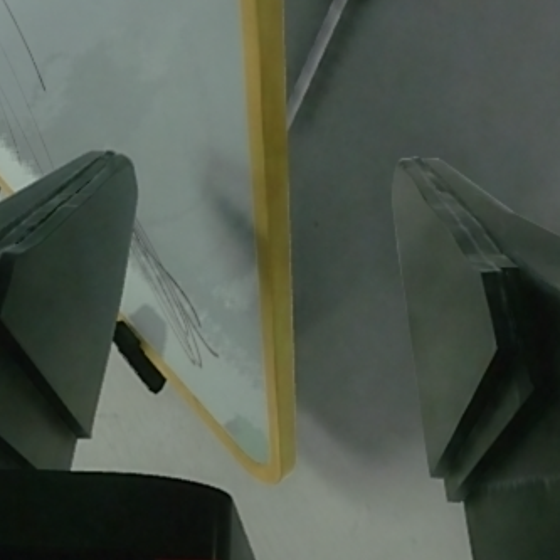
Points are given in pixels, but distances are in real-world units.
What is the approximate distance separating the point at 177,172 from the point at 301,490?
0.12 meters

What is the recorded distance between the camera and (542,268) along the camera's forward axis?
3.54 inches

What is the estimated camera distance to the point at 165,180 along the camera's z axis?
17.9cm

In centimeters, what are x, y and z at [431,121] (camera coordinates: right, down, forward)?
(4.4, -4.6, 21.4)

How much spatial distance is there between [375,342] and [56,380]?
0.427ft

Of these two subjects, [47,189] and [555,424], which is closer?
[555,424]

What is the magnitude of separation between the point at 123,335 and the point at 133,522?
22.5 cm

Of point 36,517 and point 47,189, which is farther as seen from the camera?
point 47,189

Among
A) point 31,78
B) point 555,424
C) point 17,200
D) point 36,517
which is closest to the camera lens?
point 36,517

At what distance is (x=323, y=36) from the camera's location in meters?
0.23

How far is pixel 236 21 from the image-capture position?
0.12 m

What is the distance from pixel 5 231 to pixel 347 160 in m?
0.15

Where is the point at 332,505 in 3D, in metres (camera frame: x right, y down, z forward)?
(0.016, 0.068, 0.240)

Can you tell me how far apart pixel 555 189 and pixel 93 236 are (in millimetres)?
121

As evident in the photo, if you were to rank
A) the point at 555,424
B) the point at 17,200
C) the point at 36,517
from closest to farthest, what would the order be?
the point at 36,517 < the point at 555,424 < the point at 17,200

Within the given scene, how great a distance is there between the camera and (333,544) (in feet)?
0.78

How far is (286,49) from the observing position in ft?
0.83

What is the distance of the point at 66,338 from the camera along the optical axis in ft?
0.38

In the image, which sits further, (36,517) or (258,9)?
(258,9)

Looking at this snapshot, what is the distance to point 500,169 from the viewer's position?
20.0cm

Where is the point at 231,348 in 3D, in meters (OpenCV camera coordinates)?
(-0.012, 0.017, 0.193)

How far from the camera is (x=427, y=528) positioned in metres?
0.22

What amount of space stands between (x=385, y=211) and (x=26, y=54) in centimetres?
11.8
